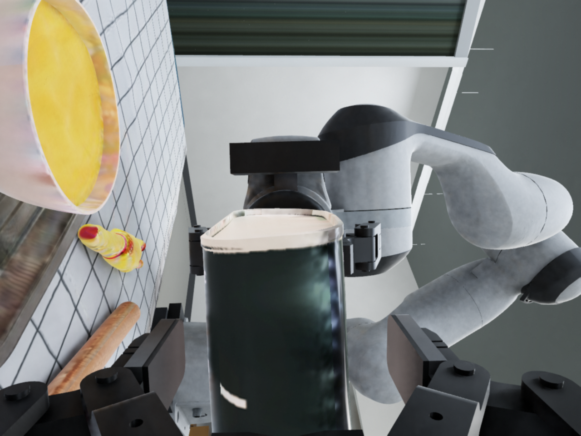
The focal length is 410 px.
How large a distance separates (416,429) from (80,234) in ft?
1.10

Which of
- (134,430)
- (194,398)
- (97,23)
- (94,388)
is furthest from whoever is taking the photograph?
(194,398)

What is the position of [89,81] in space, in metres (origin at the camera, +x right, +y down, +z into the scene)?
(-0.128, -0.086, 0.259)

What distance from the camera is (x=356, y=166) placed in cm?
41.1

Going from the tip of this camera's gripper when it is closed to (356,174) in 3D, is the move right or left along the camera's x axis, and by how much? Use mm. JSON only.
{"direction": "right", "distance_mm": 68}

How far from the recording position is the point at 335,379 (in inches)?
4.97

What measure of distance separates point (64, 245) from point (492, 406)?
273 millimetres

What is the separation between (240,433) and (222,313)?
0.145 feet

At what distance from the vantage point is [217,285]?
0.405 feet

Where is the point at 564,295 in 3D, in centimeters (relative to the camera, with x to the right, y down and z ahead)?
(41.6, 11.8, 61.8)

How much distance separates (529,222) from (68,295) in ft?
1.73

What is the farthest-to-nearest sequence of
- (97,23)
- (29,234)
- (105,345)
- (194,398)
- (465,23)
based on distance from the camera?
(465,23), (194,398), (97,23), (105,345), (29,234)

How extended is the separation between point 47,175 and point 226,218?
84 mm

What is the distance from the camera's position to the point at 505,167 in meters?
0.52

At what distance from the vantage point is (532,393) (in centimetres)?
9.4

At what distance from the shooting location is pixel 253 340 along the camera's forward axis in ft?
0.40

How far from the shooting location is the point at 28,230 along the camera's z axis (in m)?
0.27

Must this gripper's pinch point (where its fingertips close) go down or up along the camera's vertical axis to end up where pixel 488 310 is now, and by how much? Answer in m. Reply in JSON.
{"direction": "down", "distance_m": 0.112}

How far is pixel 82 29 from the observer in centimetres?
24.2

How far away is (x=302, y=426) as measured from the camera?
12.3 centimetres

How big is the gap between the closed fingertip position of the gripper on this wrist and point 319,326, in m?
0.03

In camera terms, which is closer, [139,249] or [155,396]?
[155,396]

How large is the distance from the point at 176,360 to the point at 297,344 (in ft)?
0.15

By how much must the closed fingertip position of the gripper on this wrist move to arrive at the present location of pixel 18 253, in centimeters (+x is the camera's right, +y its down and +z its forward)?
(-16.6, -2.3, 10.1)

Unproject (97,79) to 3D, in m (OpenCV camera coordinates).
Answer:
(-0.127, -0.091, 0.268)

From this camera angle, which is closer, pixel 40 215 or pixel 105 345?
pixel 40 215

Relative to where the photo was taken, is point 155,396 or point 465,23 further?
point 465,23
